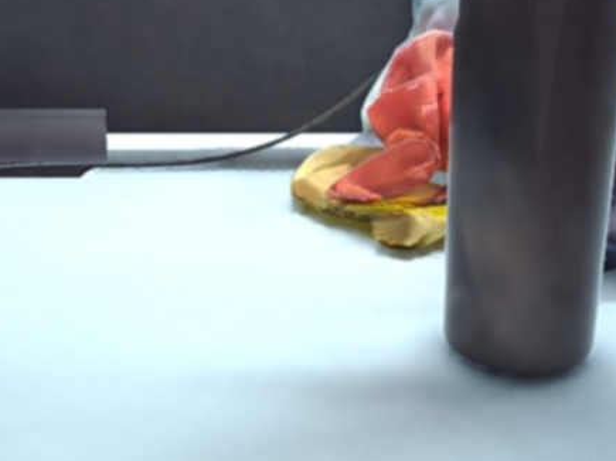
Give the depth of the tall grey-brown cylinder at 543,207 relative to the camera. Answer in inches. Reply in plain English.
The distance from the camera to the tall grey-brown cylinder at 543,207 is 11.9 in.
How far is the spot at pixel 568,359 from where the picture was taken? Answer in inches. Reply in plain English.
The camera sees the spot at pixel 568,359 at a depth of 12.9 in.
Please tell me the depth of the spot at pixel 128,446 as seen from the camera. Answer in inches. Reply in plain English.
Looking through the camera, the spot at pixel 128,446 is about 11.2 in away.
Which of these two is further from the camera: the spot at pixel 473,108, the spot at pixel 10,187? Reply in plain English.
Out of the spot at pixel 473,108 and the spot at pixel 10,187, the one further from the camera is the spot at pixel 10,187.
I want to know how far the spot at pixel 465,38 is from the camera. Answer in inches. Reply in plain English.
The distance from the camera to the spot at pixel 465,38 is 12.0 in.
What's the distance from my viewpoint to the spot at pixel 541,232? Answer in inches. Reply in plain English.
From where the picture was taken, the spot at pixel 541,232 is about 12.0 in away.
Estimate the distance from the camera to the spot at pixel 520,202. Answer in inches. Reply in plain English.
The camera is separated from the spot at pixel 520,202 by 12.0 in.
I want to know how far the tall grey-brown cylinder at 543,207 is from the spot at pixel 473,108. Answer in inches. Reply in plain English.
The real-world distance between the tall grey-brown cylinder at 543,207 and the spot at pixel 473,108 is approximately 2.0 in.
